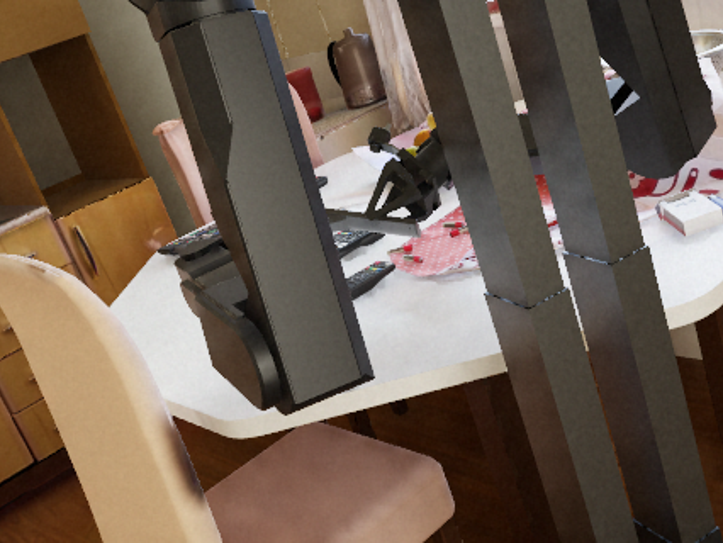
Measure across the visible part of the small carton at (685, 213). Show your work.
Physical size ~ 7.1 cm
Edges: (665, 220), (716, 203)
Size in pixels = sqrt((716 - 665)**2 + (220 - 203)**2) = 54 px
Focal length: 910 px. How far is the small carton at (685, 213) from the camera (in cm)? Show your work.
Distance = focal length * physical size / size in pixels = 910 * 7.1 / 54 = 119.6 cm
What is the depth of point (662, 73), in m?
0.999
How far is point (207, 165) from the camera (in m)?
0.762
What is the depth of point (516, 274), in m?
0.791
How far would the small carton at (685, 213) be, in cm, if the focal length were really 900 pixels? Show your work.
Distance = focal length * physical size / size in pixels = 900 * 7.1 / 54 = 118.3 cm
